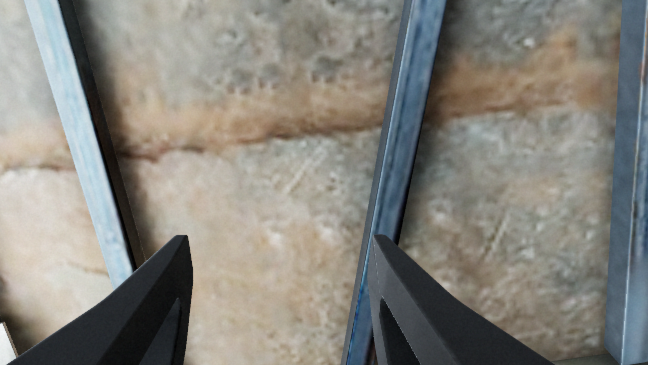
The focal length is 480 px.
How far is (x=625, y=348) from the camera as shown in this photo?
19.5 cm

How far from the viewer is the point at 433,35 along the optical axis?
0.500ft

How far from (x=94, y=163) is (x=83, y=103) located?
21 millimetres

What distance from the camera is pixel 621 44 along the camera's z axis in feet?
0.509

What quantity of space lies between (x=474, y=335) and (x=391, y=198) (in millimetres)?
99

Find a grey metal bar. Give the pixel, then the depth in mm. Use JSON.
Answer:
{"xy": [634, 282], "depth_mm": 182}

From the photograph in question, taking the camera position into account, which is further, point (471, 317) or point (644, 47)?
point (644, 47)

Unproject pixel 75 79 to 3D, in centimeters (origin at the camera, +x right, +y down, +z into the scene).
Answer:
(-8.1, -3.3, 14.7)

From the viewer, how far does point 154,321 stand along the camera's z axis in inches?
3.29

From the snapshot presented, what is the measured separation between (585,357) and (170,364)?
0.594 feet

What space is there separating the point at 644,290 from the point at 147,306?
17.9 cm

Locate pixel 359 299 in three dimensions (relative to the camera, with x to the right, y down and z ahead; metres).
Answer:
(0.012, 0.043, 0.181)

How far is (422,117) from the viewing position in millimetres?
161

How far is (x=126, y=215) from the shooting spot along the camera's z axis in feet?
0.551

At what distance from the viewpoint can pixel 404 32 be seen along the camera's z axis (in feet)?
0.503

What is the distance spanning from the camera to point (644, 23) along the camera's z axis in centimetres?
14.4
